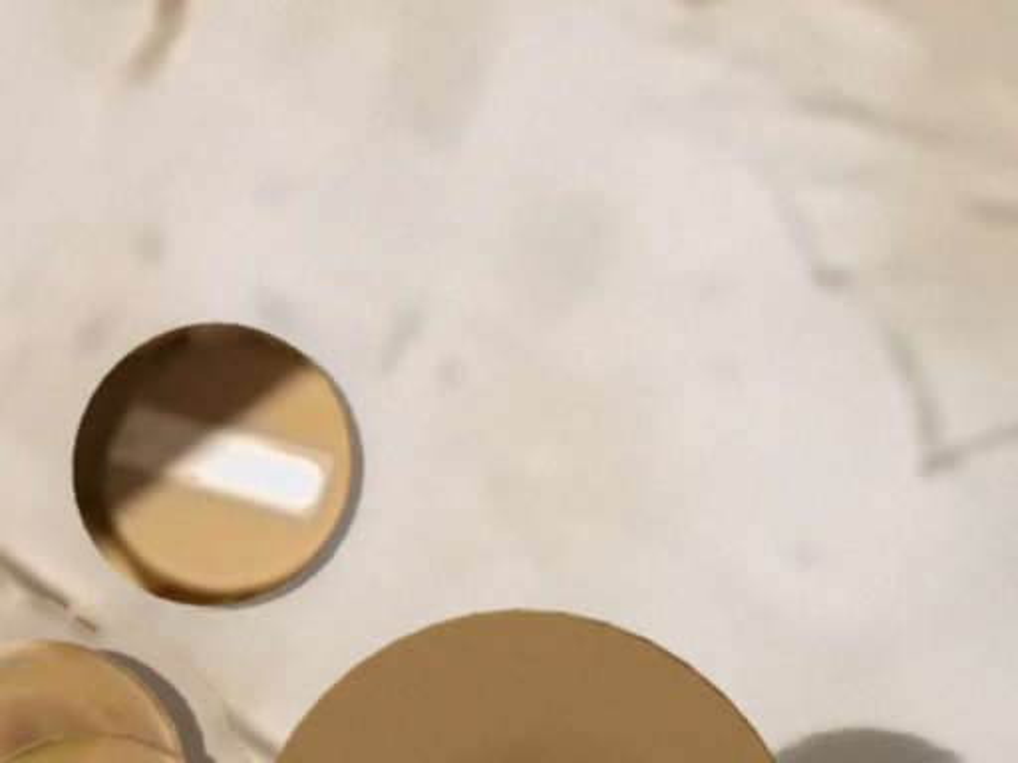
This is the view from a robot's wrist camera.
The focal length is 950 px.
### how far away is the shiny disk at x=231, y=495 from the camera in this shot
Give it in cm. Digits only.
18.3

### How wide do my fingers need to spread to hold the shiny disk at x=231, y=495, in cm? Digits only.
5.5

